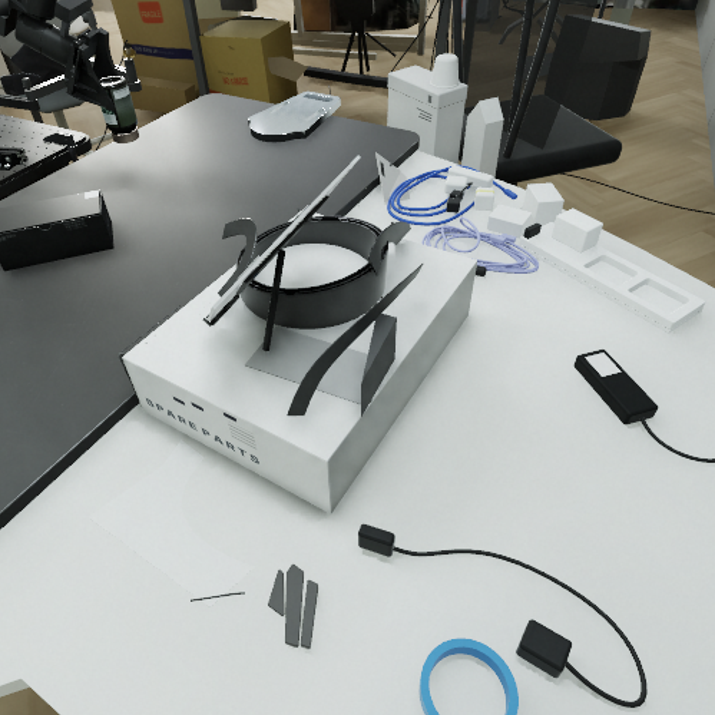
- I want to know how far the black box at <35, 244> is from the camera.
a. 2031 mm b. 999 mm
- b.
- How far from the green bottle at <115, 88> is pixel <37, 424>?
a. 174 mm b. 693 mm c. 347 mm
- b.
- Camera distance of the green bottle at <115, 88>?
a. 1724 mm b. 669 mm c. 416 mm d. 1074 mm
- d.
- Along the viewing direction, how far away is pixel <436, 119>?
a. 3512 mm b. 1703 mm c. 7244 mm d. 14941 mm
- b.
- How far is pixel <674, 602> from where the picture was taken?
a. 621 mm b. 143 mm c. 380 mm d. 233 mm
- a.
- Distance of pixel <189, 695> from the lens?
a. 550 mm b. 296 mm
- a.
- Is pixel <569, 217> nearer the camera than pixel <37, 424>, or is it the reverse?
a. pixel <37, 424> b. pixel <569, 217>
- a.
